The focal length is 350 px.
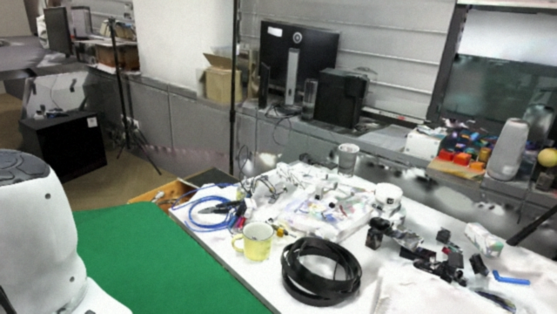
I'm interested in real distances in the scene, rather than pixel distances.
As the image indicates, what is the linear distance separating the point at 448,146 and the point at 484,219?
16.23 inches

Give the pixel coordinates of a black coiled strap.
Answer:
(321, 303)

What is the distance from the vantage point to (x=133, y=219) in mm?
1154

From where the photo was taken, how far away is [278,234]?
1132 millimetres

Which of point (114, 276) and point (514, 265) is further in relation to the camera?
point (514, 265)

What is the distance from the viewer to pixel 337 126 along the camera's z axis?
6.487 feet

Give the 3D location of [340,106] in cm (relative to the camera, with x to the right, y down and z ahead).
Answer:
(34.9, -28.1, 194.1)

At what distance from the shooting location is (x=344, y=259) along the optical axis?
1024 millimetres

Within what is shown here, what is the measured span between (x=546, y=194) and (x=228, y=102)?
1.708 metres

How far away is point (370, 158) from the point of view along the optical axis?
1.811 meters

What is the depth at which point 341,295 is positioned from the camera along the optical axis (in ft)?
2.940

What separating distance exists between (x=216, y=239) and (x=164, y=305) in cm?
30.3

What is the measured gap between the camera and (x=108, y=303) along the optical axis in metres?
0.332

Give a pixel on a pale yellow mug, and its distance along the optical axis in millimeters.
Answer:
(266,233), 1085 millimeters

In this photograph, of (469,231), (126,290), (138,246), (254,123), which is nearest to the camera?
(126,290)

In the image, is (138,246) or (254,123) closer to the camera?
(138,246)

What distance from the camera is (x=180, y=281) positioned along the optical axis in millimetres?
926

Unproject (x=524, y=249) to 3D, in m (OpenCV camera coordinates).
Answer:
(0.830, 0.313, 1.168)

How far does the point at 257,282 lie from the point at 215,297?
0.134m
